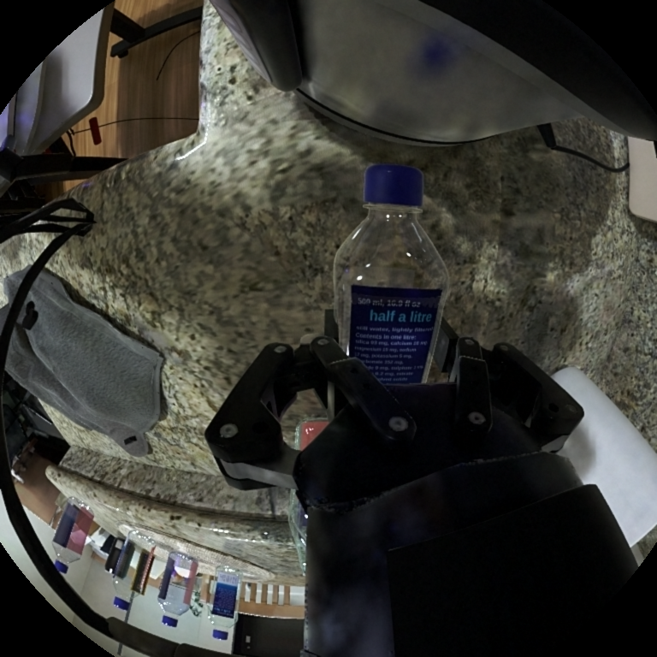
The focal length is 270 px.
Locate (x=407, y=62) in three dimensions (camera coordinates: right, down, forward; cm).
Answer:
(2.9, -9.8, 6.2)

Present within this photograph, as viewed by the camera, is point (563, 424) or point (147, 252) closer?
point (563, 424)

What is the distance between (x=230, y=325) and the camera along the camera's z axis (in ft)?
0.869

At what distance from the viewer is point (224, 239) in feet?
0.738

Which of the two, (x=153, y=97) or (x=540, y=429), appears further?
(x=153, y=97)

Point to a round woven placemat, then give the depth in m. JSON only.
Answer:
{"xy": [211, 559], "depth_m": 0.370}

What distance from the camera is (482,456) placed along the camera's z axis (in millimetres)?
63

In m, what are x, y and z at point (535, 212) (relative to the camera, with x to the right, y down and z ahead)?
(0.221, -0.124, 0.209)

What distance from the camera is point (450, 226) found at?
8.73 inches

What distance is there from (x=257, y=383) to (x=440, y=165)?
232 millimetres

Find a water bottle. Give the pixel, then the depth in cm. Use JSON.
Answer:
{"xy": [175, 588], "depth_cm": 28.4}

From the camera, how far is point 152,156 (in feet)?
0.601

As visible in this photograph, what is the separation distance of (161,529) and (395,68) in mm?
599

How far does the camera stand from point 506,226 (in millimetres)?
219

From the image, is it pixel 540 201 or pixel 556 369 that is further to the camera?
pixel 556 369

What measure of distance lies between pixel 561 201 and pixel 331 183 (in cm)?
26.2

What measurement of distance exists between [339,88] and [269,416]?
0.164 metres

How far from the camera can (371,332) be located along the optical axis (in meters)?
0.131

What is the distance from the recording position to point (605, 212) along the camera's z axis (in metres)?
0.197
